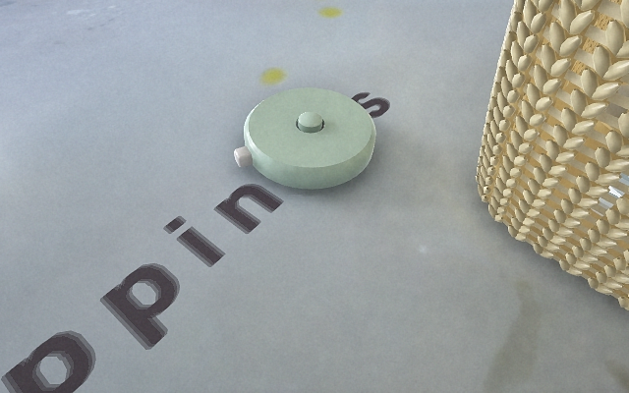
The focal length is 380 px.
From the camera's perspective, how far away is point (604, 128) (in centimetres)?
16.5

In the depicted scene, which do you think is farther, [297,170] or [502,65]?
[297,170]

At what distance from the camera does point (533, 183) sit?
0.10m

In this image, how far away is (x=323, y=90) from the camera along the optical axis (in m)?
0.16

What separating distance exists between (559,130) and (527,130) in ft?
0.04

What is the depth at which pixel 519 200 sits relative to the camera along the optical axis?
11.2cm

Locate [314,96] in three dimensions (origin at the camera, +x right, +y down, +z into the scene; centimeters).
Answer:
(0.0, -4.1, 15.6)

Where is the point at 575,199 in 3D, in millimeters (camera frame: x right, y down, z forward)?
(66, 1, 96)

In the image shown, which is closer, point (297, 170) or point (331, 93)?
point (297, 170)

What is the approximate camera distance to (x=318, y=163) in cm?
13.1

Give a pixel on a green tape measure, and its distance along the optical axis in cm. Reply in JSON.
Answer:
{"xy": [321, 152], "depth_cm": 13.5}

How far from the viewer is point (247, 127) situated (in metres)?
0.14

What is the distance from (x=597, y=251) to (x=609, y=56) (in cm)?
5.5

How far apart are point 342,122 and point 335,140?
0.01 meters

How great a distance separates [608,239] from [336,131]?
8.9 cm

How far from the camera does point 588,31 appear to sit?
7.4 cm

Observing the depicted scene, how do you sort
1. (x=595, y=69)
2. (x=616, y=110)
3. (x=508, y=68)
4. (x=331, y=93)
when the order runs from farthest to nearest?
(x=331, y=93) > (x=616, y=110) > (x=508, y=68) > (x=595, y=69)

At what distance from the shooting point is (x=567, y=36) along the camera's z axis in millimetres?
78
